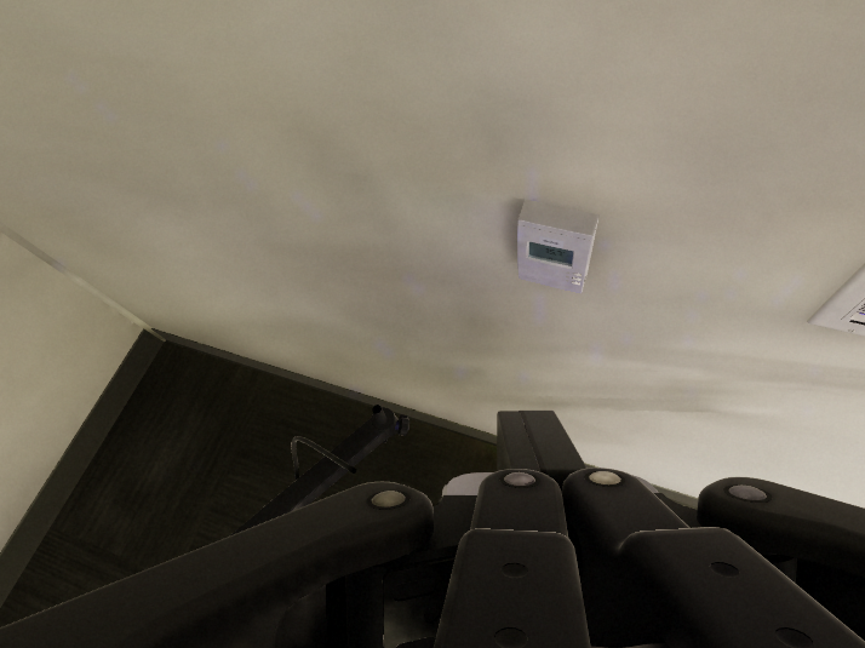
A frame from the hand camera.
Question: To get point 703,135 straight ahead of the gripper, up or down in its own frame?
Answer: For pointing at point 703,135, the required vertical shift in the gripper's own frame is up.

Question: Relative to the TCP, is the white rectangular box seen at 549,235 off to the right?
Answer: yes

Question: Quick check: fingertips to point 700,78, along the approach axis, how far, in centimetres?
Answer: The remaining forward travel before the fingers are even with point 700,78 is 25.9 centimetres.

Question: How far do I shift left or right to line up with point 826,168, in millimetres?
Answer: I need to move sideways to line up with point 826,168, and the move is 248 millimetres to the right.

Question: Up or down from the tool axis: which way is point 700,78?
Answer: In gripper coordinates, the vertical direction toward point 700,78 is up.

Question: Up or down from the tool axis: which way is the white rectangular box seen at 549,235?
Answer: For pointing at the white rectangular box seen at 549,235, the required vertical shift in the end effector's frame is up.

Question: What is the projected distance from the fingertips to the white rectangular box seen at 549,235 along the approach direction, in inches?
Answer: The forward offset of the white rectangular box seen at 549,235 from the gripper's fingertips along the approach axis is 16.5 inches.

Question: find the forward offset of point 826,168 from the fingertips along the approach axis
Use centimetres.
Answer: Looking down the gripper's axis, the fingertips are behind point 826,168 by 28.3 centimetres.

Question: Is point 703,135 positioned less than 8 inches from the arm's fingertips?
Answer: no

